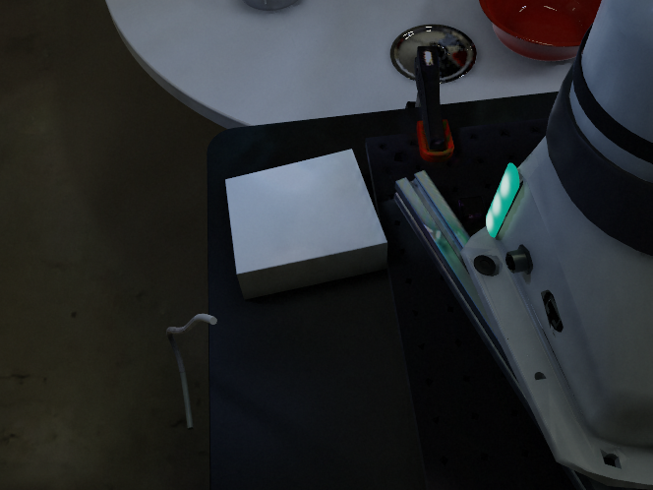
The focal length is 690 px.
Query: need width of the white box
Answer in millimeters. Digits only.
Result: 108
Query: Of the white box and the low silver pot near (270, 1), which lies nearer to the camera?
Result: white box
